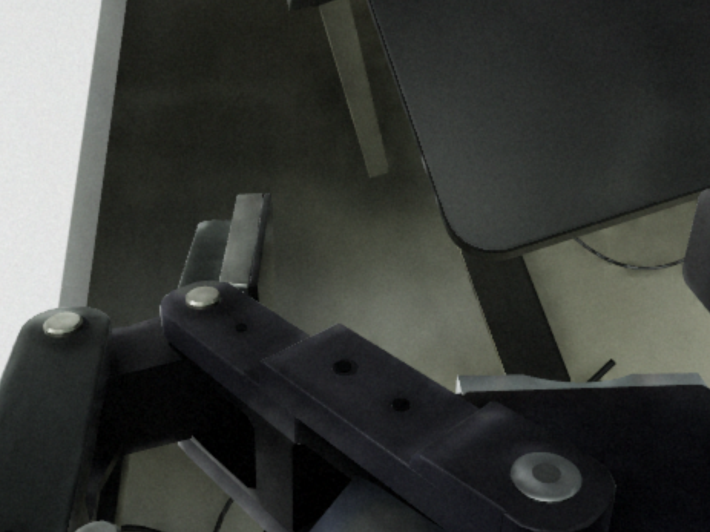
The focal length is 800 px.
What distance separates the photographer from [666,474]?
8.6 centimetres

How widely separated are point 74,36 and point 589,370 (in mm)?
813

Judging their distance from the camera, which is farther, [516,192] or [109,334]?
[516,192]

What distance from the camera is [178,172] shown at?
1.181m

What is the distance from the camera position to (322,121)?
3.834ft

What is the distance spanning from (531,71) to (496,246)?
0.075 meters

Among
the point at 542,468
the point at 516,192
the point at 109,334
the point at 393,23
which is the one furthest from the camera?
the point at 393,23

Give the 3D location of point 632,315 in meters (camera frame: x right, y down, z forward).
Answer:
(0.357, 0.063, 1.039)

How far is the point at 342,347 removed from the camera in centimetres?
9.6

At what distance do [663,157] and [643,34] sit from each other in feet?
0.174

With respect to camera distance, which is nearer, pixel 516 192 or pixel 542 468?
pixel 542 468

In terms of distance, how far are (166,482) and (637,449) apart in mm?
1054

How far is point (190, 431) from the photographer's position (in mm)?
117

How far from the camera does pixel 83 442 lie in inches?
3.43

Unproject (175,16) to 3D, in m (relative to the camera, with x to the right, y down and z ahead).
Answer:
(-0.285, -0.397, 1.251)

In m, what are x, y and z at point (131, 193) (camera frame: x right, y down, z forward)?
(-0.335, -0.108, 1.183)

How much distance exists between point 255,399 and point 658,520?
0.047m

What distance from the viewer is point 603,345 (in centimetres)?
103.5

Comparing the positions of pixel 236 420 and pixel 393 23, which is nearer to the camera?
pixel 236 420

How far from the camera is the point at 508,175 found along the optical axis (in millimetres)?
314

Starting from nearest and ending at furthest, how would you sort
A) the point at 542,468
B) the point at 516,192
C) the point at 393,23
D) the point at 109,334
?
the point at 542,468, the point at 109,334, the point at 516,192, the point at 393,23

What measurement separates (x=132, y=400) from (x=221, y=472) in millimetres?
16

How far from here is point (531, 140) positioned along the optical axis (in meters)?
0.317
